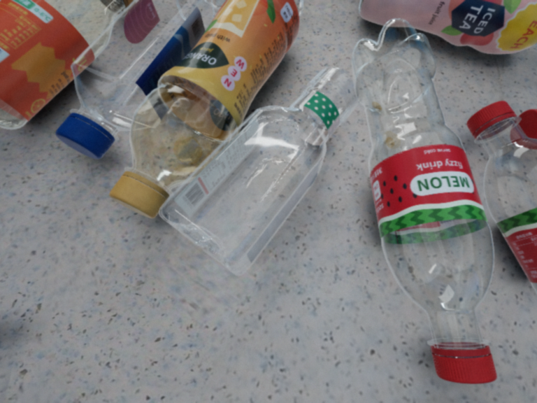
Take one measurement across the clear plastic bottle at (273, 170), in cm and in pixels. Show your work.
Physical span ~ 6.6 cm
Endpoints: (229, 135), (304, 195)
Span in pixels = sqrt((304 - 229)**2 + (195 - 135)**2) = 96 px
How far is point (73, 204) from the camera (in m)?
0.20
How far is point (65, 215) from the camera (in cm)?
20.0
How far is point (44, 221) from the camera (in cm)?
19.7
